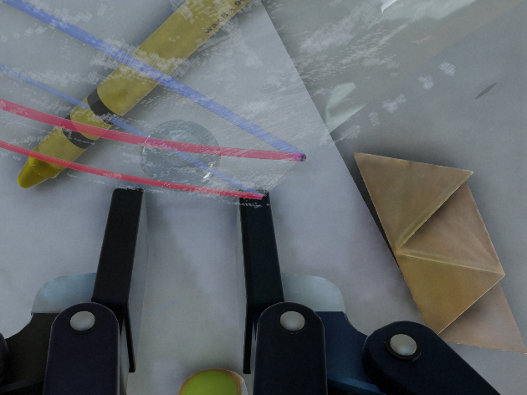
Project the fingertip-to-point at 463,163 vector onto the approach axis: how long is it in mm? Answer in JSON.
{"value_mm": 6}
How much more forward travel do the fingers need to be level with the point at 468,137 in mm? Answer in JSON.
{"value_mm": 6}
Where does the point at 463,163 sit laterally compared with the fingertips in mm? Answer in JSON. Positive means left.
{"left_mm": -65}
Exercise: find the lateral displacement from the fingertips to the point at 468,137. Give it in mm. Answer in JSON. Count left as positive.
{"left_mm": -64}
